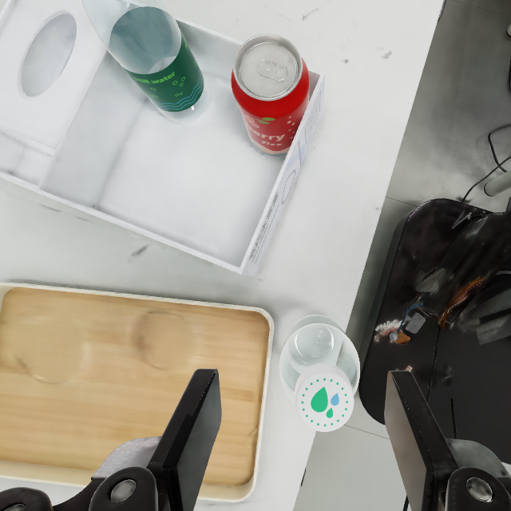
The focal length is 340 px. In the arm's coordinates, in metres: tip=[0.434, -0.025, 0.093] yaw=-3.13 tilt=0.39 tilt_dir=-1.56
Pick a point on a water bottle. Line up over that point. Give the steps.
Water bottle: at (128, 39)
Where the gripper would land: (305, 332)
Gap right in the picture ≈ -0.131 m
Gap up in the picture ≈ 0.215 m
Picture right, in the arm's axes = (cos(yaw), sin(yaw)) = (cos(-3.13), sin(-3.13)) = (-1.000, -0.012)
Picture up, in the arm's axes = (-sin(yaw), cos(yaw)) = (0.012, -1.000)
Move = gap right · picture right + gap up · picture up = -0.131 · (-1.000, -0.012) + 0.215 · (0.012, -1.000) = (0.134, -0.213) m
Goal = tip + move = (0.434, -0.025) + (0.134, -0.213) = (0.568, -0.238) m
Distance to move = √(0.134² + (-0.213)²) = 0.252 m
Lined up already (within 0.02 m)? 0.252 ≥ 0.02, so no
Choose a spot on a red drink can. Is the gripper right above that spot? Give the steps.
Red drink can: at (275, 101)
Where the gripper would land: (305, 332)
Gap right in the picture ≈ -0.024 m
Gap up in the picture ≈ 0.178 m
Picture right, in the arm's axes = (cos(yaw), sin(yaw)) = (cos(-3.13), sin(-3.13)) = (-1.000, -0.012)
Picture up, in the arm's axes = (-sin(yaw), cos(yaw)) = (0.012, -1.000)
Move = gap right · picture right + gap up · picture up = -0.024 · (-1.000, -0.012) + 0.178 · (0.012, -1.000) = (0.026, -0.178) m
Goal = tip + move = (0.434, -0.025) + (0.026, -0.178) = (0.460, -0.203) m
Distance to move = √(0.026² + (-0.178)²) = 0.180 m
Lined up (within 0.02 m)? 0.180 ≥ 0.02, so no
